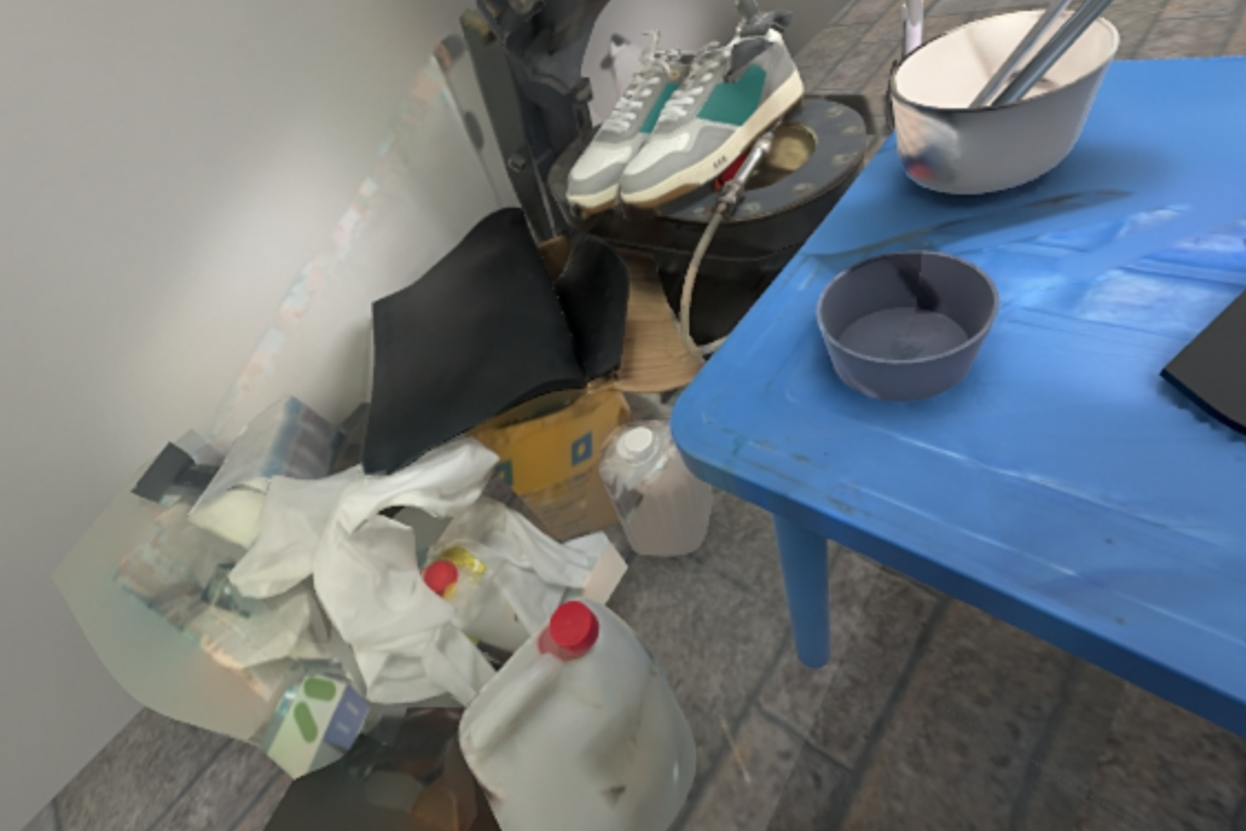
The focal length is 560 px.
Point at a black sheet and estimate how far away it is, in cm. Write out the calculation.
Position in the image: (438, 325)
Opposite edges: (373, 373), (624, 262)
Apparent span = sqrt((624 - 373)^2 + (373 - 262)^2) = 274 px
Actual span: about 36.7 cm
Depth = focal length * actual span / apparent span = 560 * 36.7 / 274 = 75.0 cm
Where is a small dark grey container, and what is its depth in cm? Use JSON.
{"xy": [880, 341], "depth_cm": 31.2}
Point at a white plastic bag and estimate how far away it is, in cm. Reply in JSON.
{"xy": [321, 529], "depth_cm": 59.3}
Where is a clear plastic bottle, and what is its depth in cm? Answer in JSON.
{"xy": [637, 487], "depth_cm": 64.7}
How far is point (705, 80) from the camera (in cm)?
61.3
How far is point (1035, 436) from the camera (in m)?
0.254
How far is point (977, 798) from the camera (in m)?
0.532
